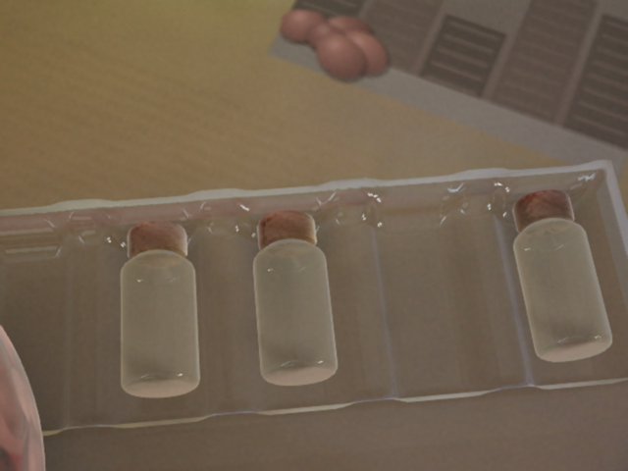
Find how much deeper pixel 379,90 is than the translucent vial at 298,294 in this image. 5.6 cm
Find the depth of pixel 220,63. 26.8 cm
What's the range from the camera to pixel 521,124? 26.1 cm
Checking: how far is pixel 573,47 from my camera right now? 27.3 cm
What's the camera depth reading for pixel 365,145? 25.6 cm
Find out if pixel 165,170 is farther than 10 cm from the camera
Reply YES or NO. YES
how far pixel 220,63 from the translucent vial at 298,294 9.3 cm
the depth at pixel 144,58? 26.8 cm
